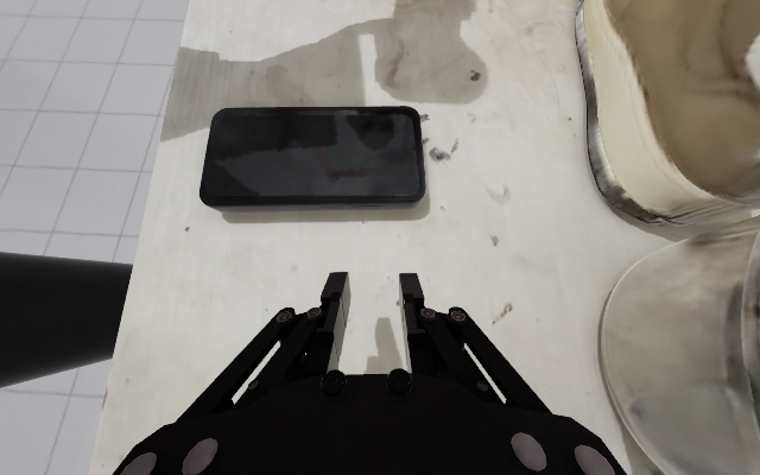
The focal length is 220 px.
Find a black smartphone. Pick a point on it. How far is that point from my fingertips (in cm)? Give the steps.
Where the fingertips would meet: pixel (374, 285), depth ≈ 10.8 cm
Black smartphone: pixel (343, 141), depth ≈ 16.6 cm
Forward = object depth − fingertip depth = 16.6 − 10.8 = 5.8 cm
Right of the fingertips ≈ -2.4 cm
Down from the fingertips ≈ -9.4 cm
Distance = √(forward² + right² + down²) = √(5.8² + (-2.4)² + (-9.4)²) = 11.3 cm
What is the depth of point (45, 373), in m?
0.226
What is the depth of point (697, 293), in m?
0.102
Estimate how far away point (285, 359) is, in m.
0.062
